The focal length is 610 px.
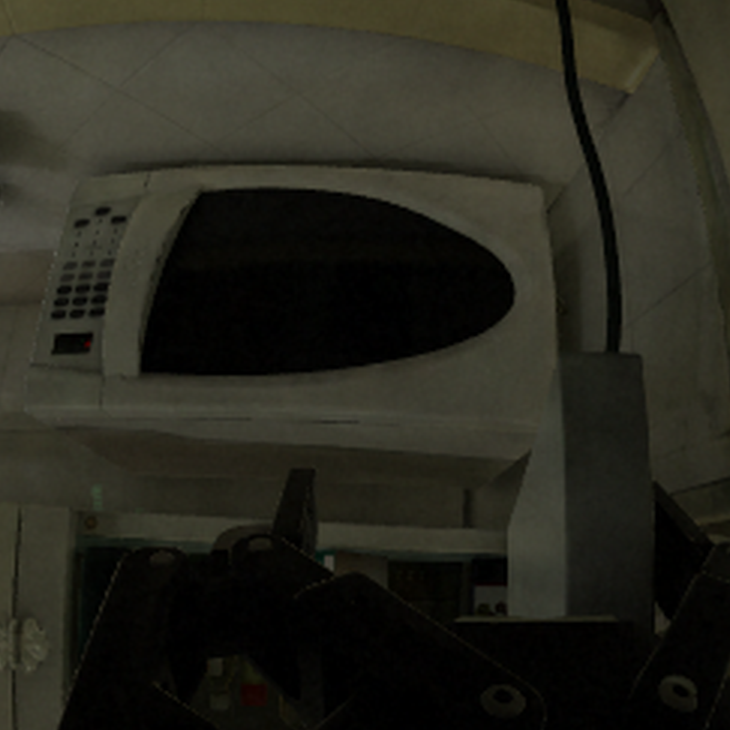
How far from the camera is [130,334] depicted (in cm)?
47.2

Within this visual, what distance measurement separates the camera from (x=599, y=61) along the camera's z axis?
0.425 metres

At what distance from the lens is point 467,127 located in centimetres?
52.4

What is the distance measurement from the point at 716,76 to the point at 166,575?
435 mm

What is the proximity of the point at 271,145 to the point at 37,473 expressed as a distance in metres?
0.541

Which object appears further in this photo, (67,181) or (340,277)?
(67,181)

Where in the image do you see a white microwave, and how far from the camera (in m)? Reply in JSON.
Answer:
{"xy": [268, 295], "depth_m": 0.497}

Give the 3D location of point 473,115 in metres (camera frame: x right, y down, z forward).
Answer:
(0.091, -0.225, 0.508)

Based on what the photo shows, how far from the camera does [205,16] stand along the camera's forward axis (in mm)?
406

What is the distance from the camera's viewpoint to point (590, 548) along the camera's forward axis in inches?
4.95

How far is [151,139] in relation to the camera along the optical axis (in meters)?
0.540

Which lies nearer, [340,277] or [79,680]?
[79,680]

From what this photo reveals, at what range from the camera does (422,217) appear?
0.536 meters

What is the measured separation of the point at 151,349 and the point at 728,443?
1.389ft

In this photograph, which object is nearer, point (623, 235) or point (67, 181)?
point (623, 235)

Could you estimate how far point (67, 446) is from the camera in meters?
0.775

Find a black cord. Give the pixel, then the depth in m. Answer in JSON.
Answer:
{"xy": [566, 49], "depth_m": 0.348}

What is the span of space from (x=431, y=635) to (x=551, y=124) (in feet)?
1.719

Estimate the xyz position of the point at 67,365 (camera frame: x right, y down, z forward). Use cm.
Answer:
(-25.1, -1.1, 47.7)
